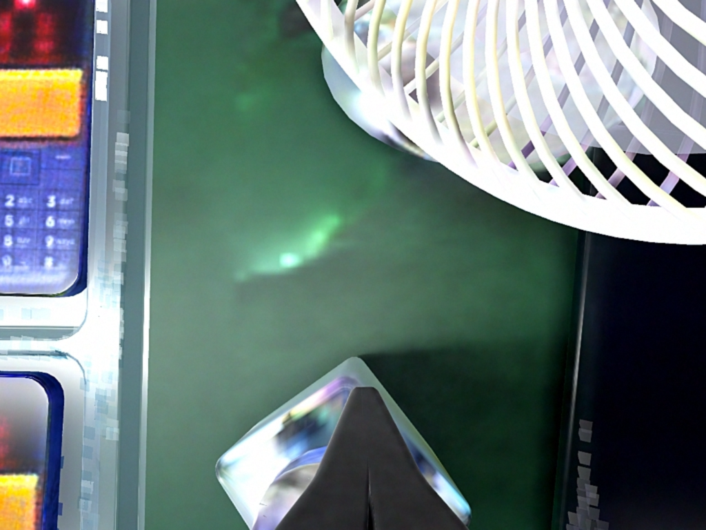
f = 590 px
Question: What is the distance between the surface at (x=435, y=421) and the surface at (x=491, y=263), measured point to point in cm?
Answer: That's roughly 7.0 centimetres.

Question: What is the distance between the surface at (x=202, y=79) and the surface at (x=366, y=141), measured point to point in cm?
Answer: That's roughly 7.5 centimetres.

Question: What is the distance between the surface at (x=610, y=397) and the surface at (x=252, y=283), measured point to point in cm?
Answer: That's roughly 15.2 centimetres.

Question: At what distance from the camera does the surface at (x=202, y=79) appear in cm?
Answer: I'd estimate 25.0 centimetres.

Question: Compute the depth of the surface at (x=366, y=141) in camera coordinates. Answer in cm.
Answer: It's roughly 24.9 centimetres from the lens.

